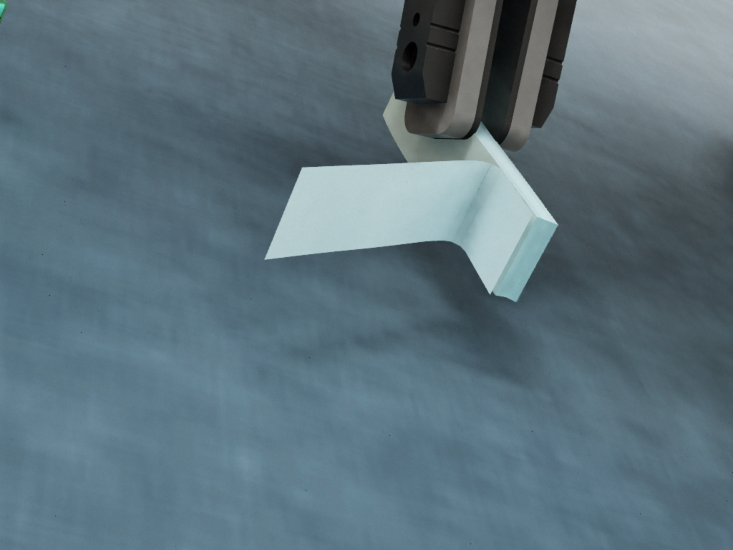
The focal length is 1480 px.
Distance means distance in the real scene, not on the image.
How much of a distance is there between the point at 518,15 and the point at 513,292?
0.204ft

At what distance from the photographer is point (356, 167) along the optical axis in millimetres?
270

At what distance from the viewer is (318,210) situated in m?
0.270

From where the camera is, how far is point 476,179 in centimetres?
30.1

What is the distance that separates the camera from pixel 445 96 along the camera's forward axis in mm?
310

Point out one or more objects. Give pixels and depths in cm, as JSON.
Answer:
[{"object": "light blue bent strip", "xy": [358, 203], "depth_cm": 27.8}]

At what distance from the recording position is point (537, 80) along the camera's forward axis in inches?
12.40

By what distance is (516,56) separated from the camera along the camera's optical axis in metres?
0.314

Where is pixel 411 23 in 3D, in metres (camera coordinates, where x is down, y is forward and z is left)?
(-0.053, 0.315, -0.009)

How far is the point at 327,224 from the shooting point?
0.274m

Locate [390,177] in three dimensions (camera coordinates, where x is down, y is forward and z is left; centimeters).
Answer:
(-1.8, 28.0, -0.5)

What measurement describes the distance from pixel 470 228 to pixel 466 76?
3.2 centimetres

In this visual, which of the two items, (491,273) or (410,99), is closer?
(491,273)

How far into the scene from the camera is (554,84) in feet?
1.056

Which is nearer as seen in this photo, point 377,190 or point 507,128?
point 377,190

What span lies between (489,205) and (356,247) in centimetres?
3.3

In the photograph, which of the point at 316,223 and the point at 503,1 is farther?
the point at 503,1
